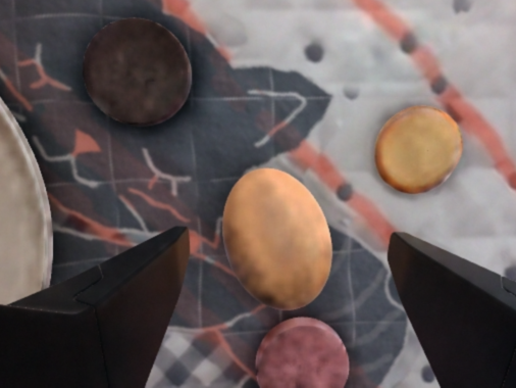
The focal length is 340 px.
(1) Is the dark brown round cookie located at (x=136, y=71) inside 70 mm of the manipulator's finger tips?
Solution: No.
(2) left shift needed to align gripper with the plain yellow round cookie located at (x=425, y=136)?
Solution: No.
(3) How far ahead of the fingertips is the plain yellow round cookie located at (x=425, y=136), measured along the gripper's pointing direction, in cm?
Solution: Approx. 5.8 cm.
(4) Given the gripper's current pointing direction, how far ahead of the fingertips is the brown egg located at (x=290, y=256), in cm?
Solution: Approx. 0.7 cm.
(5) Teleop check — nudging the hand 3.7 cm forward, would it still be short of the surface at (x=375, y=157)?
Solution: Yes.
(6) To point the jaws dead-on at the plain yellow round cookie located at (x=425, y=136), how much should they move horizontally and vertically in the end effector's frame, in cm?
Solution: Right by 6.6 cm, up by 2.4 cm.
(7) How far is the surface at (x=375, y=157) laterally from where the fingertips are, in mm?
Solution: Right by 45 mm.
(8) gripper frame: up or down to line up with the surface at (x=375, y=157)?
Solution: Up.
